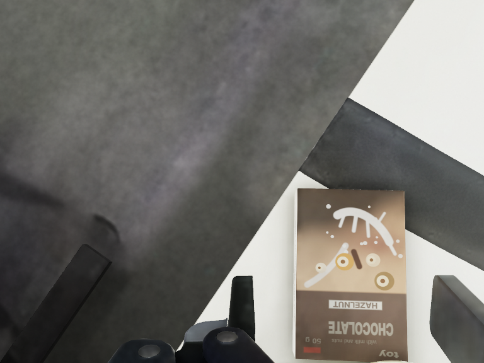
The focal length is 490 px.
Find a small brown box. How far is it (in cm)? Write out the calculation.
Pixel: (346, 245)
Endpoints: (349, 361), (352, 189)
Apparent span = √((352 − 349)² + (361 − 189)²) = 172 px
True span ≈ 7.5 cm
Depth = focal length × true span ÷ apparent span = 490 × 7.5 ÷ 172 = 21.4 cm
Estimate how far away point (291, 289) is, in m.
0.238
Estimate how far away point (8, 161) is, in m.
1.061
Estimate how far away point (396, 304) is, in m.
0.216
